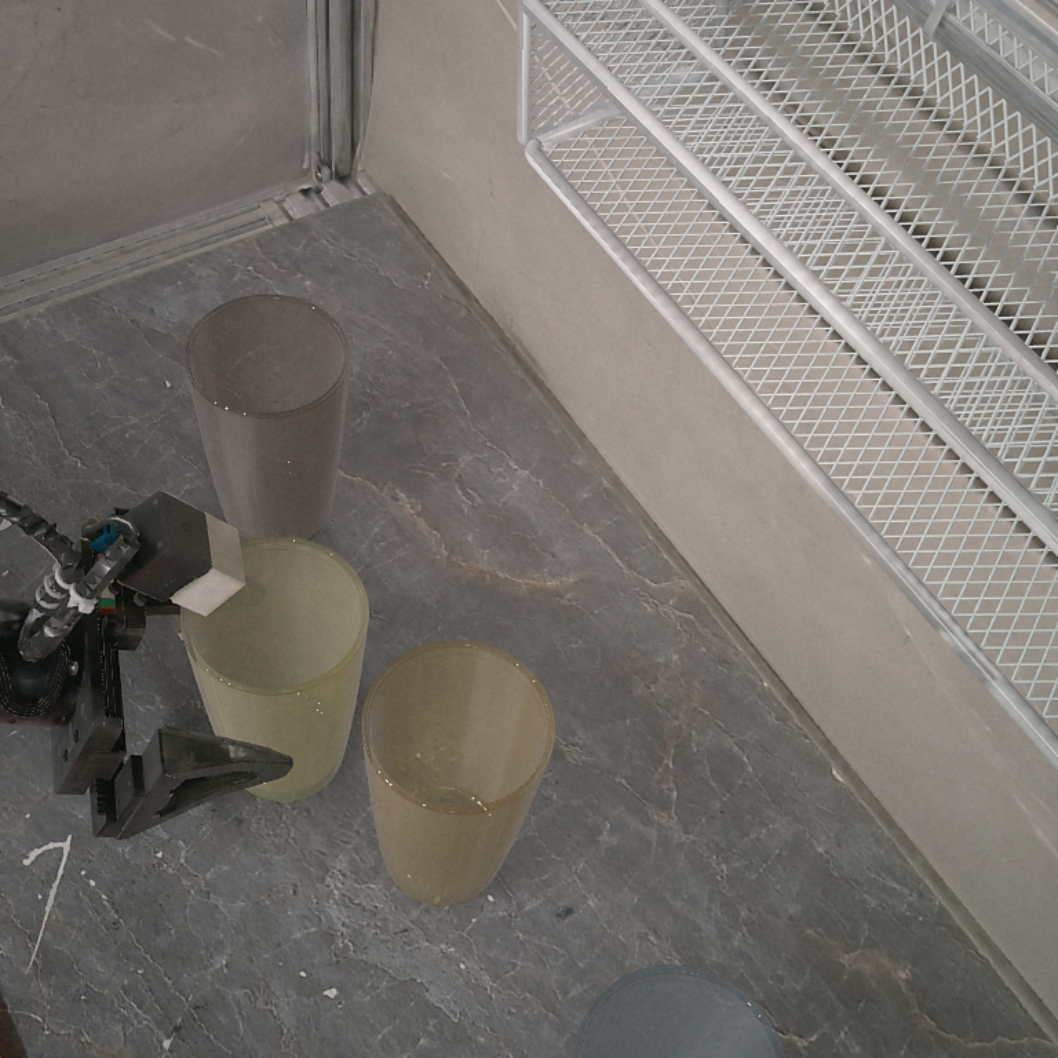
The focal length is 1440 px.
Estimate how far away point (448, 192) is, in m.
0.975
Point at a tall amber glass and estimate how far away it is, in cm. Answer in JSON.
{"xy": [455, 820], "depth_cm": 61.1}
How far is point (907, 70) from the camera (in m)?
0.580
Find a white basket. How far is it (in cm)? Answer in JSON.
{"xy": [984, 464], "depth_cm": 43.3}
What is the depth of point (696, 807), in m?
0.767
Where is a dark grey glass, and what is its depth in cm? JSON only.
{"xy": [258, 364], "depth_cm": 80.1}
